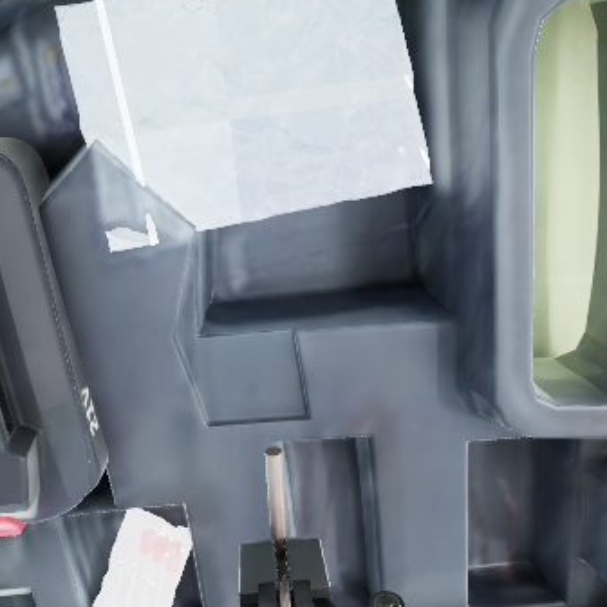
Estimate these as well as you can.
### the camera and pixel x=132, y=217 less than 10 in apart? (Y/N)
Y

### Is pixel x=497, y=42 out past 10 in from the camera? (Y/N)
N

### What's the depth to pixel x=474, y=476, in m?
0.216 m

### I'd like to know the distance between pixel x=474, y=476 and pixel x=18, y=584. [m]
0.146 m

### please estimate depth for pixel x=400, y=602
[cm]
14.3 cm

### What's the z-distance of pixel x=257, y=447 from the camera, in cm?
18.8 cm

